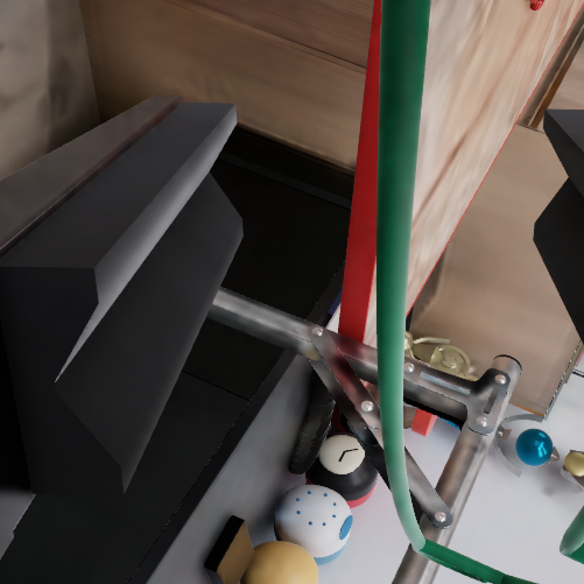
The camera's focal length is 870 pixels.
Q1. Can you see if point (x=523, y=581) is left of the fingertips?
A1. No

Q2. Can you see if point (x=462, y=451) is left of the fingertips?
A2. No

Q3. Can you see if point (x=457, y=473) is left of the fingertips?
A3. No

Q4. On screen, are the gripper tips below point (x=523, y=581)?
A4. No

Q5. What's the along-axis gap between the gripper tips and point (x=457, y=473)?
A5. 333 mm

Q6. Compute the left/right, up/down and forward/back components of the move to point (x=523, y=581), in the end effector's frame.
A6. Right 52 mm, down 197 mm and forward 137 mm

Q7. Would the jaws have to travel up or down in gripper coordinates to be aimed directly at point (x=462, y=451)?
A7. Down

